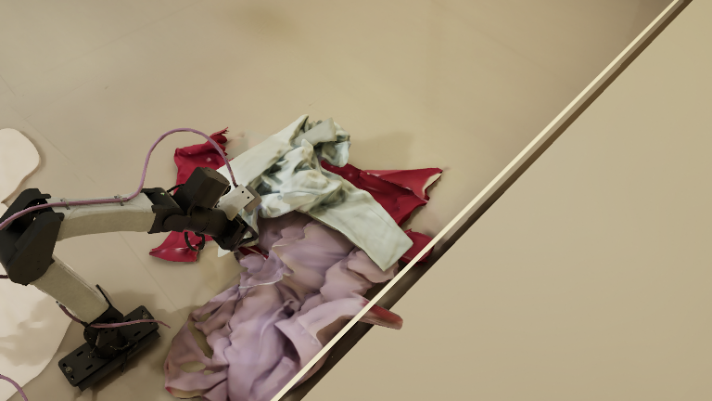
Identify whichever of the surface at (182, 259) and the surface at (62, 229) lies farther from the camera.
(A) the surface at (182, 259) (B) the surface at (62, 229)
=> (A)
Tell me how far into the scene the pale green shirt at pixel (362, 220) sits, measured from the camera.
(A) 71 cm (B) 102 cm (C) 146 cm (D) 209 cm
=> (C)
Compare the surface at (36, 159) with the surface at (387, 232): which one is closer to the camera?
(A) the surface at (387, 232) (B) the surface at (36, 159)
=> (A)
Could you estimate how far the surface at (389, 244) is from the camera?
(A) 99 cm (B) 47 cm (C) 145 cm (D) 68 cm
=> (C)
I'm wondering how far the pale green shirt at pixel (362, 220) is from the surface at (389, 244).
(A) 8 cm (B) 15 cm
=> (A)
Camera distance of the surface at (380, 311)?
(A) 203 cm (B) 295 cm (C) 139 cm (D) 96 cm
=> (C)
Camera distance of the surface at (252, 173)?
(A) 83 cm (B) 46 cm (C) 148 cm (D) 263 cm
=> (C)
